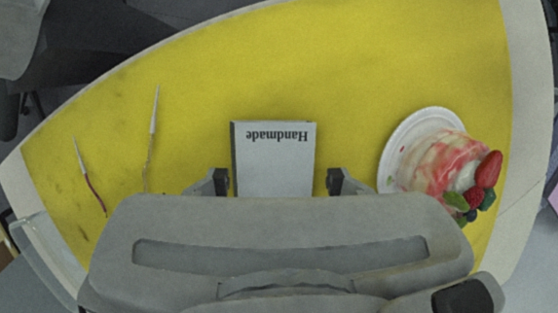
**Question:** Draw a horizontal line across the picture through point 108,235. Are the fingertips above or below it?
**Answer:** above

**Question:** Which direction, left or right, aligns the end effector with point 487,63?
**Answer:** right

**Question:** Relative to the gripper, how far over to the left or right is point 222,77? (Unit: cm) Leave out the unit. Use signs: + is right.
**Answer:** -4.6

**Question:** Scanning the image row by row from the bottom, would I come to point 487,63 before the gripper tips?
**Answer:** no

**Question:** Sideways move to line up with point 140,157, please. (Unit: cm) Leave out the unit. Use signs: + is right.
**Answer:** -13.3

